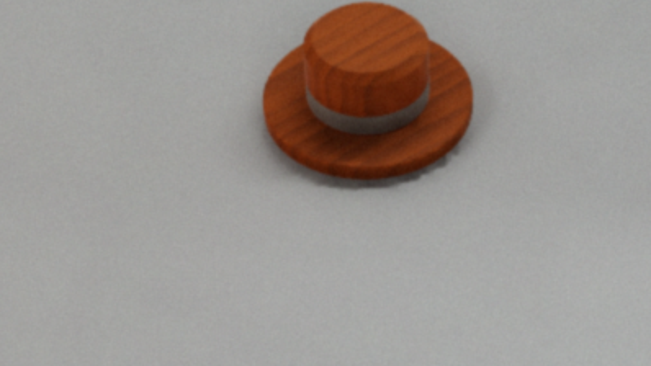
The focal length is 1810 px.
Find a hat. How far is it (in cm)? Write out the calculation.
Pixel: (391, 84)
Opposite edges: (303, 164), (429, 39)
Size in pixels = √((429 − 303)² + (164 − 39)²) = 177 px
Actual size ≈ 3.0 cm
Depth = focal length × actual size ÷ size in pixels = 1810 × 3.0 ÷ 177 = 30.7 cm
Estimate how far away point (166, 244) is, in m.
0.289
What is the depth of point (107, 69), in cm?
31.9
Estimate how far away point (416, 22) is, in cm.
30.5
